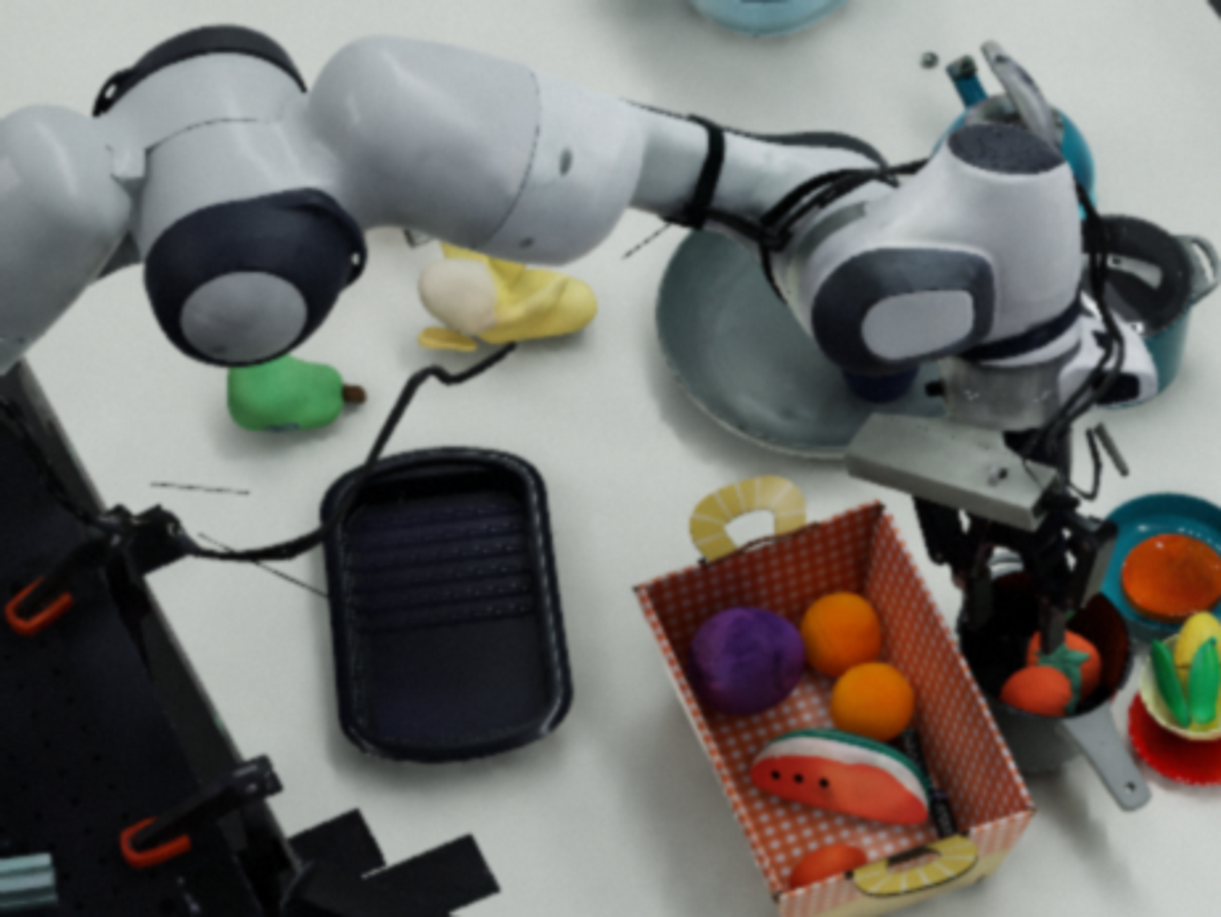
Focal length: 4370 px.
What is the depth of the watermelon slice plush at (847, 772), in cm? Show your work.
True span ≈ 11.4 cm
Edges: (761, 752), (929, 792)
Apparent span = √((929 - 761)² + (792 - 752)²) = 173 px
Distance = focal length · true span / apparent span = 4370 · 11.4 / 173 = 288.0 cm
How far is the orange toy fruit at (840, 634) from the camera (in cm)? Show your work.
True span ≈ 5.1 cm
Edges: (830, 594), (850, 668)
Apparent span = √((850 - 830)² + (668 - 594)²) = 77 px
Distance = focal length · true span / apparent span = 4370 · 5.1 / 77 = 289.4 cm
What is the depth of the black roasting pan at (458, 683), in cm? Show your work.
True span ≈ 15.4 cm
Edges: (330, 619), (560, 590)
Apparent span = √((560 - 330)² + (619 - 590)²) = 232 px
Distance = focal length · true span / apparent span = 4370 · 15.4 / 232 = 290.1 cm
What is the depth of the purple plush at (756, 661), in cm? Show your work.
True span ≈ 8.0 cm
Edges: (687, 661), (806, 661)
Apparent span = 806 - 687 = 119 px
Distance = focal length · true span / apparent span = 4370 · 8.0 / 119 = 293.8 cm
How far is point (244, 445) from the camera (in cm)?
304.5
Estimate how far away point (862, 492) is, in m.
3.020
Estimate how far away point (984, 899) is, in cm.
282.4
